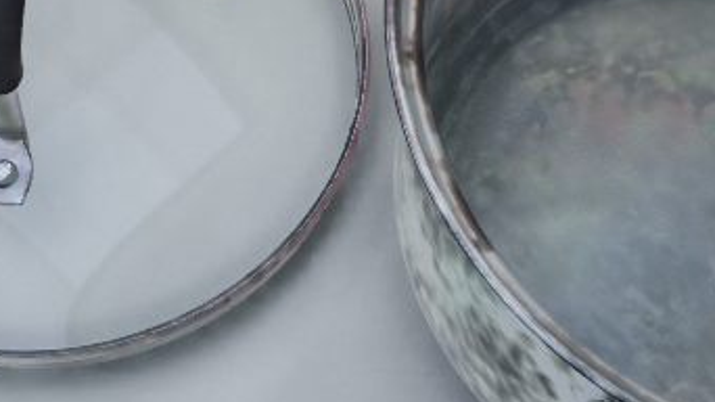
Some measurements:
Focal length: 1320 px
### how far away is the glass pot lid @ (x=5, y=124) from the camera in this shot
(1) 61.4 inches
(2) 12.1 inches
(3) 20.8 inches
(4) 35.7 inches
(2)

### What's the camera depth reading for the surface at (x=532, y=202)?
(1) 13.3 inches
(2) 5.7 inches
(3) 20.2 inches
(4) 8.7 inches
(1)

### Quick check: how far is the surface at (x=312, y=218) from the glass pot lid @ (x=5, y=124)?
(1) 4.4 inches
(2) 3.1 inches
(2)

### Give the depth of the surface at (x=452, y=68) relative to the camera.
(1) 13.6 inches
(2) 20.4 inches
(1)

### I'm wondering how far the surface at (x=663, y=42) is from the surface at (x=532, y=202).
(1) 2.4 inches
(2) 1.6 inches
(1)

